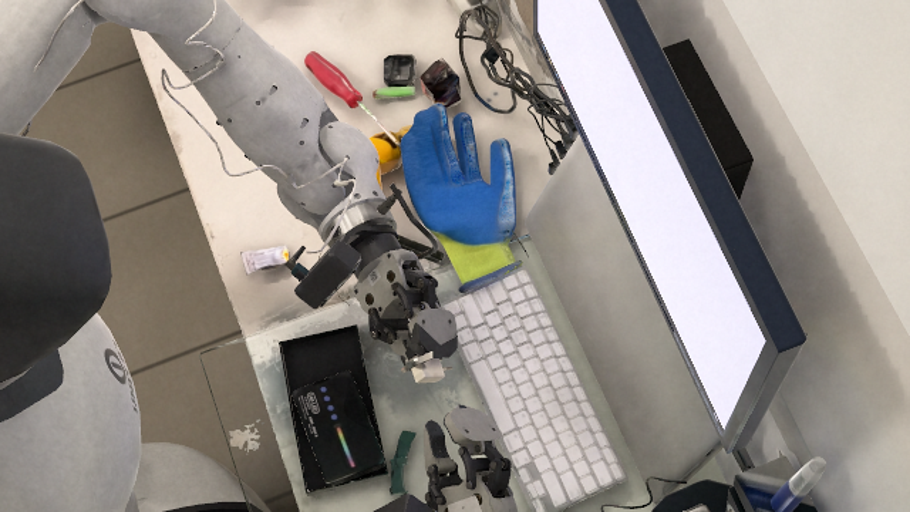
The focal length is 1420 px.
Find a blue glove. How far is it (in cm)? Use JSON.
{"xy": [481, 251], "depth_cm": 171.4}
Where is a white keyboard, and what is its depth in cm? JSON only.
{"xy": [499, 324], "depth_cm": 167.7}
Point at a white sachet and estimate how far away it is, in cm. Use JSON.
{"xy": [277, 253], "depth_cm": 173.1}
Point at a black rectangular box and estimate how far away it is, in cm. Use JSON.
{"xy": [349, 447], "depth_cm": 161.1}
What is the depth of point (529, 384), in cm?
164.4
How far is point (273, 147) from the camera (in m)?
1.469
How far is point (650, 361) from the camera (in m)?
1.534
